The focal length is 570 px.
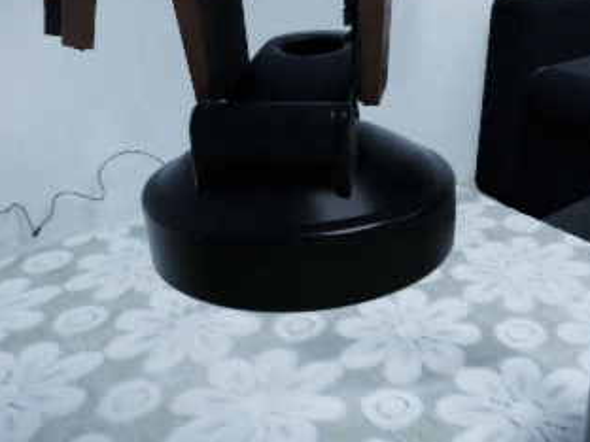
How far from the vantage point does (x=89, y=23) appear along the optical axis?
56.8 cm

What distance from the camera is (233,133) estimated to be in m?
0.137

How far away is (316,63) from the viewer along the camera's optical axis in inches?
6.39

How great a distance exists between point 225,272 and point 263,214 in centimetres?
1.6

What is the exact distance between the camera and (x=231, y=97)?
15.5 cm

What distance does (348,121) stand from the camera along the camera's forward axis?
13.2 cm

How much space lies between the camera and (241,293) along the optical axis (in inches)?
5.43

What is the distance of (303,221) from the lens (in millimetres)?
133

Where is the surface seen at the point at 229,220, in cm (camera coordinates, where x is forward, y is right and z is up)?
(13.7, -1.5, 0.0)

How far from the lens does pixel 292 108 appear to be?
0.136 meters

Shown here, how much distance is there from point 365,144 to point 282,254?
0.042 m

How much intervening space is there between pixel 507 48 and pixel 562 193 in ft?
1.293

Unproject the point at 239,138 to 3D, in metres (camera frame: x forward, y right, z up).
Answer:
(0.137, -0.012, 0.019)

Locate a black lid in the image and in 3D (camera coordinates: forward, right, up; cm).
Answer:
(326,218), at (13.4, 0.8, 0.1)
